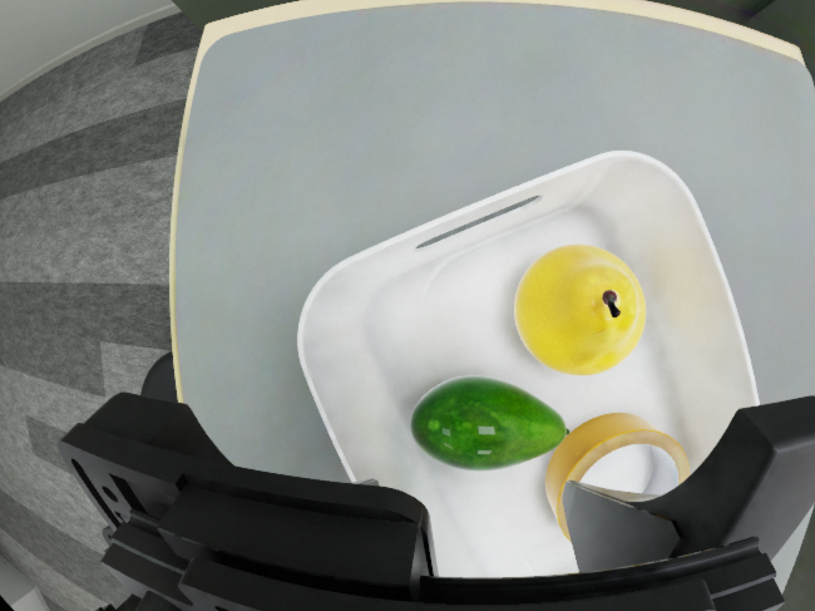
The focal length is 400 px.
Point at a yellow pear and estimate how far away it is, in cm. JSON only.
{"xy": [584, 292], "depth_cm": 17.1}
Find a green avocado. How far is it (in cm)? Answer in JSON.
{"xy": [469, 428], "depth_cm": 20.2}
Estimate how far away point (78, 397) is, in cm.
101.5
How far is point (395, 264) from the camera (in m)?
0.209
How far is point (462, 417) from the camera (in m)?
0.204
